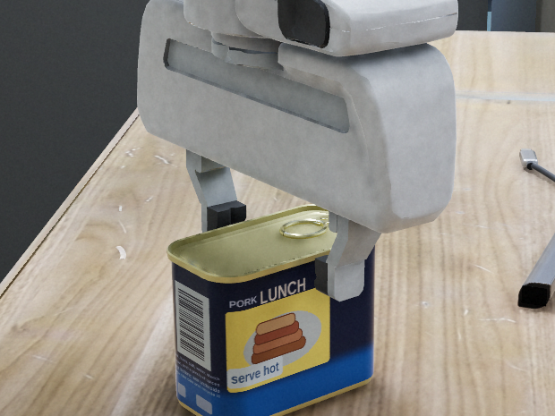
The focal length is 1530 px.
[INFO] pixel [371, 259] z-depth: 0.744 m
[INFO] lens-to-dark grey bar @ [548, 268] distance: 0.864 m
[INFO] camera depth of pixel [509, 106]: 1.219 m
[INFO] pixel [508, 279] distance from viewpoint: 0.894 m
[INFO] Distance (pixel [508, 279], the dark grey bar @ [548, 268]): 0.035 m
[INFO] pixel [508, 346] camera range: 0.810 m
